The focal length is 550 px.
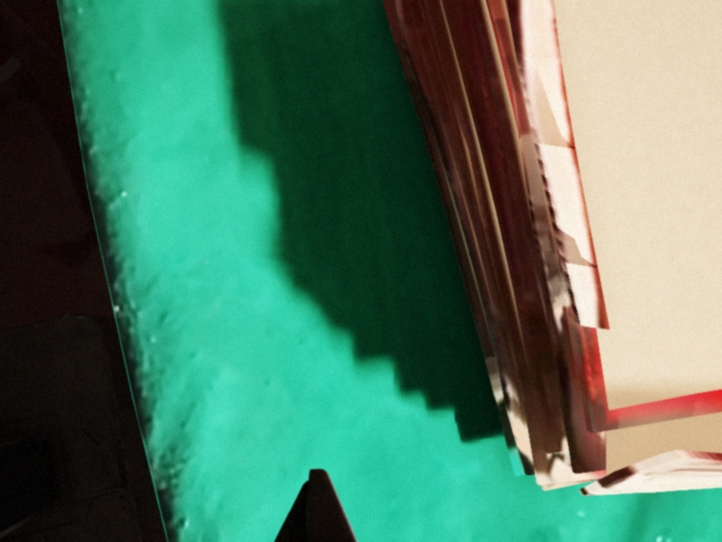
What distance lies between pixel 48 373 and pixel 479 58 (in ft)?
3.23

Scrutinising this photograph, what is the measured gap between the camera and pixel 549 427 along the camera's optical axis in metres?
0.16

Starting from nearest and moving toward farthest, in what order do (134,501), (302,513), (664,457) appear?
(302,513), (664,457), (134,501)

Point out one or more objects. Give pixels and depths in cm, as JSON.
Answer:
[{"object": "stacked square sheet", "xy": [594, 411], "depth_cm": 13.5}]

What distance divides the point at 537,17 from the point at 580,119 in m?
0.03

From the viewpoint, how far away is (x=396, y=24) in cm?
21.3

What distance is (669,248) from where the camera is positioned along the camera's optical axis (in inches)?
5.53

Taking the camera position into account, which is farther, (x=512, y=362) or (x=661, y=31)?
(x=512, y=362)

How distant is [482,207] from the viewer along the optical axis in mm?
167

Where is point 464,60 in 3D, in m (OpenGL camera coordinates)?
(0.031, 0.064, -0.168)

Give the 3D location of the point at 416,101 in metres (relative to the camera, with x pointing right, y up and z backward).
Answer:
(0.021, 0.064, -0.208)

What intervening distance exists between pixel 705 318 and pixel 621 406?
0.03m

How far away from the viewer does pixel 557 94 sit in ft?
0.42

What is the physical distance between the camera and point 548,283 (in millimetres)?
141

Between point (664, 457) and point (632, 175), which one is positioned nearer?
point (664, 457)

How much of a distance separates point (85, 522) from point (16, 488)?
5.72 inches

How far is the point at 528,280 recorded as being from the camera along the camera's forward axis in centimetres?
16.1

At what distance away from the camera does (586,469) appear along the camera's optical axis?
13.7 centimetres
